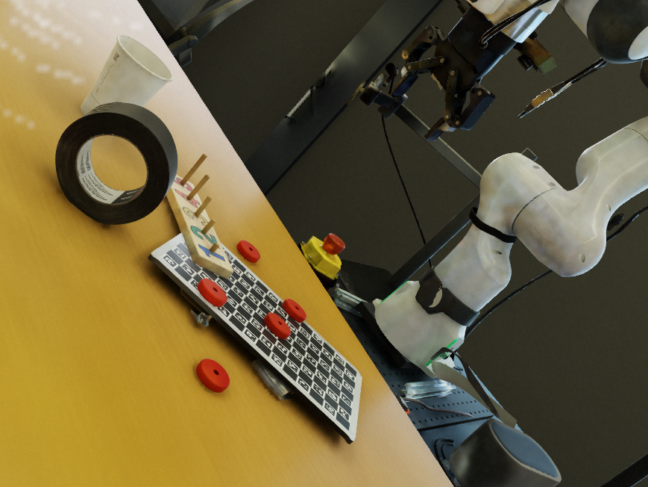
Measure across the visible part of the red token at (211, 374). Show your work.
Actual size: about 3.7 cm
Edge pixels: (199, 362), (226, 389)
Apparent size = sqrt((226 - 199)^2 + (389 - 362)^2) = 38 px
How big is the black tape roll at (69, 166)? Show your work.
Actual size: about 13.1 cm
Edge pixels: (66, 198), (168, 129)
Apparent size = sqrt((168 - 66)^2 + (198 - 129)^2) = 123 px
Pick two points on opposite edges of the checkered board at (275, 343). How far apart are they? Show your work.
Actual size: about 29.9 cm
Edge pixels: (166, 242), (357, 420)
Apparent size = sqrt((357 - 166)^2 + (420 - 242)^2) = 261 px
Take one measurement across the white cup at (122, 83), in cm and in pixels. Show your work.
Actual size: about 7.2 cm
Edge pixels: (100, 72), (151, 98)
Apparent size = sqrt((151 - 100)^2 + (98 - 72)^2) = 57 px
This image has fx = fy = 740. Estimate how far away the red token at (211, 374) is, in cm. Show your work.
Depth = focal length * actual size / apparent size = 740 * 3.7 / 38 = 72.1 cm
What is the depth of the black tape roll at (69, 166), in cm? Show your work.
Depth = focal length * actual size / apparent size = 740 * 13.1 / 123 = 78.8 cm
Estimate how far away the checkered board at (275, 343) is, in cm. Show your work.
Depth = focal length * actual size / apparent size = 740 * 29.9 / 261 = 84.8 cm
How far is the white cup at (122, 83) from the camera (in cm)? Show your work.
Depth = focal length * actual size / apparent size = 740 * 7.2 / 57 = 93.5 cm
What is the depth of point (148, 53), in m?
1.006
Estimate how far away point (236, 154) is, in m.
1.324
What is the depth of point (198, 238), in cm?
88.5
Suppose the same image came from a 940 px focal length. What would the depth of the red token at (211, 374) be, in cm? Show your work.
Depth = focal length * actual size / apparent size = 940 * 3.7 / 38 = 91.5 cm
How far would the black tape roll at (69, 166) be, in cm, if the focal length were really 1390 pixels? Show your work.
Depth = focal length * actual size / apparent size = 1390 * 13.1 / 123 = 148.0 cm
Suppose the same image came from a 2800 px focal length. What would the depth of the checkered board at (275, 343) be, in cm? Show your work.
Depth = focal length * actual size / apparent size = 2800 * 29.9 / 261 = 320.8 cm
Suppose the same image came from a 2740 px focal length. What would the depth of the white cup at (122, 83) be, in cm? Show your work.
Depth = focal length * actual size / apparent size = 2740 * 7.2 / 57 = 346.1 cm
